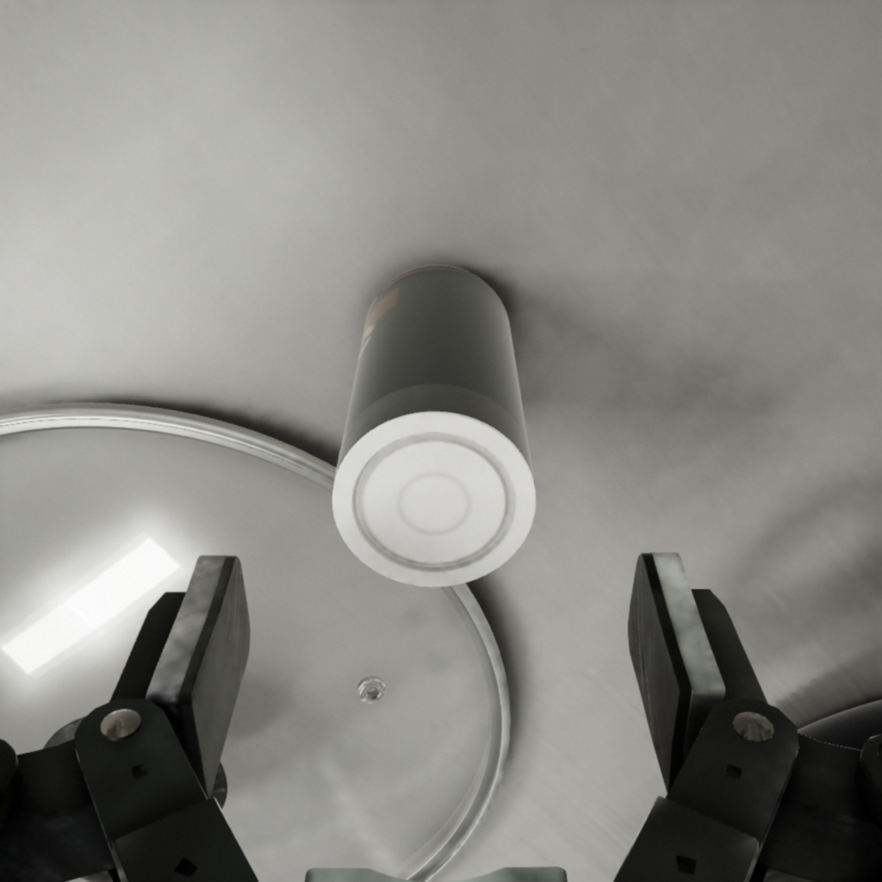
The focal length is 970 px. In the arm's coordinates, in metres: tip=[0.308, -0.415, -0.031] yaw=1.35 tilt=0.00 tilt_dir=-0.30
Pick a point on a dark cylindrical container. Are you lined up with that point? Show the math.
Dark cylindrical container: at (469, 342)
Spot straight below the gripper: (437, 520)
Offset right in the picture ≈ 0.007 m
Offset up in the picture ≈ 0.023 m
Picture right, in the arm's axes = (cos(yaw), sin(yaw)) = (cos(1.35), sin(1.35)) = (0.219, 0.976)
Picture up, in the arm's axes = (-sin(yaw), cos(yaw)) = (-0.976, 0.219)
Move = offset right × picture right + offset up × picture up = 0.007 × (0.219, 0.976) + 0.023 × (-0.976, 0.219) = (-0.021, 0.012) m
New position = tip + move = (0.308, -0.415) + (-0.021, 0.012) = (0.287, -0.403) m
Distance to move = √((-0.021)² + 0.012²) = 0.024 m
Lined up (within 0.02 m)? 0.024 ≥ 0.02, so no
